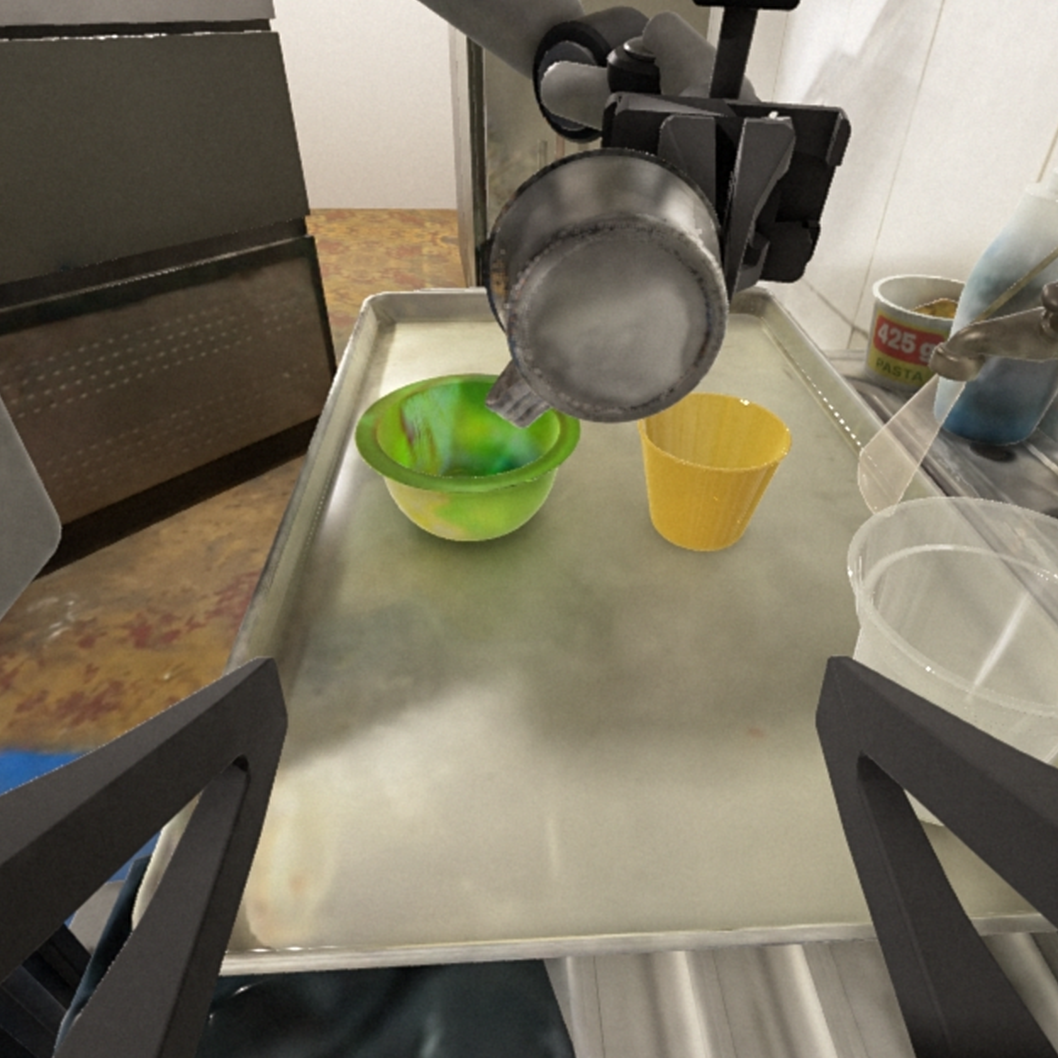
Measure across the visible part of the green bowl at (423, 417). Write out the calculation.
Real span ≈ 13.0 cm
Edge pixels: (374, 403), (545, 498)
Span in pixels = √((545 − 374)² + (498 − 403)²) = 196 px
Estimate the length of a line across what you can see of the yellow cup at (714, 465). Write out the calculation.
Real span ≈ 9.9 cm
Edge pixels: (714, 393), (714, 545)
Span in pixels = 545 − 393 = 152 px
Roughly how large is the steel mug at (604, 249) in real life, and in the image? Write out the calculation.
Real span ≈ 9.2 cm
Edge pixels: (603, 147), (607, 423)
Span in pixels = √((607 − 603)² + (423 − 147)²) = 276 px
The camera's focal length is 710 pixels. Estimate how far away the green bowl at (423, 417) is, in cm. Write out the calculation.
Distance = focal length × real span / span in pixels = 710 × 13.0 / 196 = 47.1 cm
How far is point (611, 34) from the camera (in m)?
0.396
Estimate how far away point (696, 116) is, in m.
0.280
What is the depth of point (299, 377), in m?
1.808
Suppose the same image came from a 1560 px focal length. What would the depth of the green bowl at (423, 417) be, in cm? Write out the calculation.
Distance = focal length × real span / span in pixels = 1560 × 13.0 / 196 = 103.5 cm
